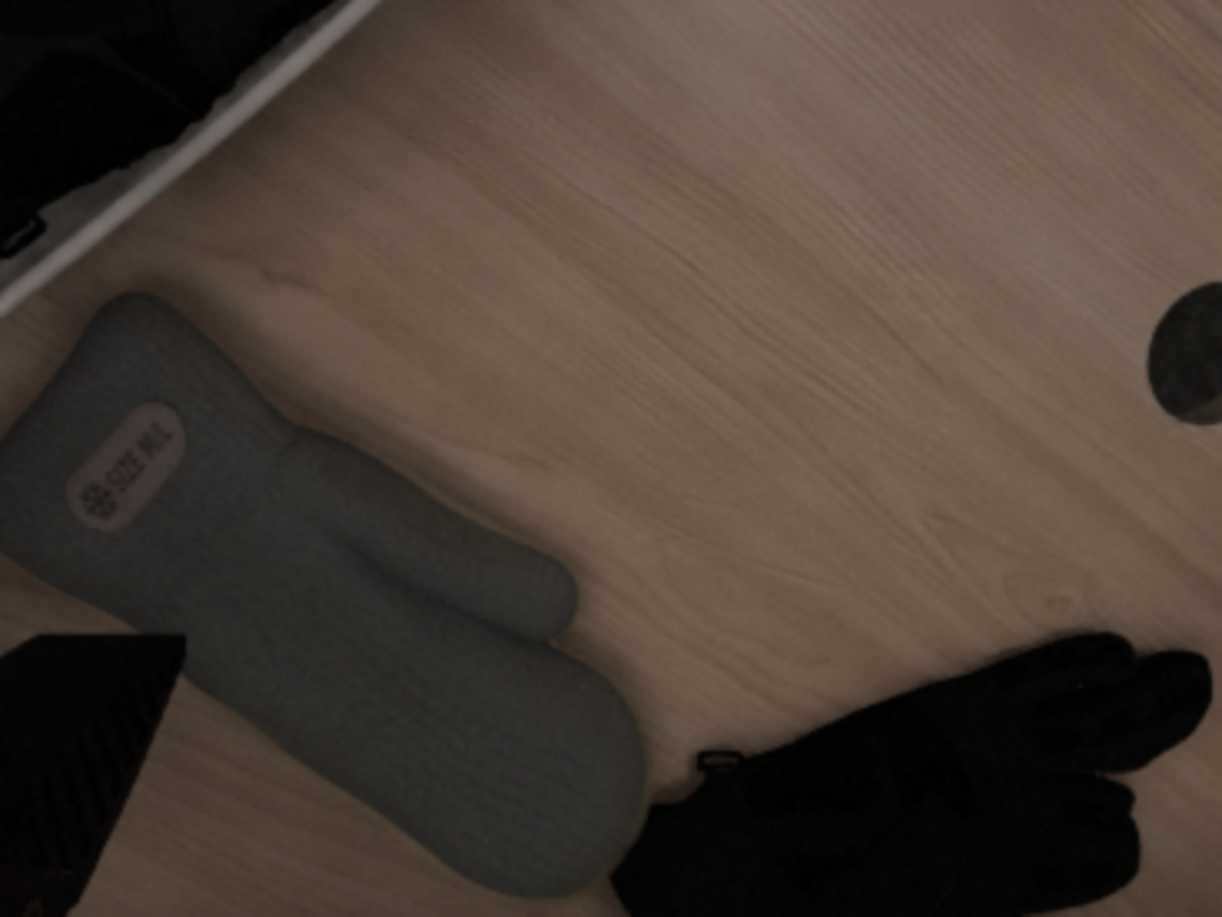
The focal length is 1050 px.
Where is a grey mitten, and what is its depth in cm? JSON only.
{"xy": [356, 553], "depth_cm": 29.1}
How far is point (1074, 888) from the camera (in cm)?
36.3
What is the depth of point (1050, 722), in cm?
35.2
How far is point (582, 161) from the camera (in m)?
0.31
